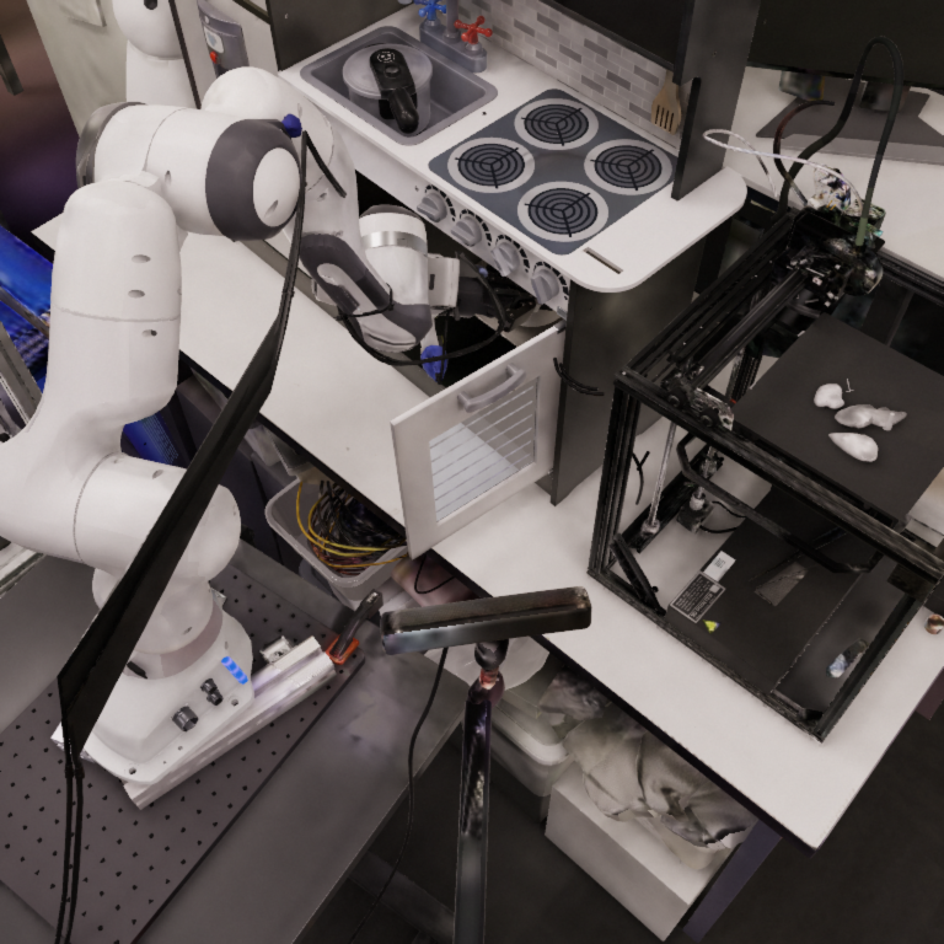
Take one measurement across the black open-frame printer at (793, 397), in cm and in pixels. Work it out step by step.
Physical span ≈ 72.4 cm
Opposite edges: (751, 694), (826, 164)
Span in the image = √((826 − 751)² + (694 − 164)²) = 535 px
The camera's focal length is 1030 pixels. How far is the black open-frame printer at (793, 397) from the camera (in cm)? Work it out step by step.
Depth = focal length × physical span / span in the image = 1030 × 72.4 / 535 = 139.4 cm
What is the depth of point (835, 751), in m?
1.45
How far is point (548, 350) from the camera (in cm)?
138.4
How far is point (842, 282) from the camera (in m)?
1.27
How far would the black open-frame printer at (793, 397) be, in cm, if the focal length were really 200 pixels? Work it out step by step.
Depth = focal length × physical span / span in the image = 200 × 72.4 / 535 = 27.1 cm
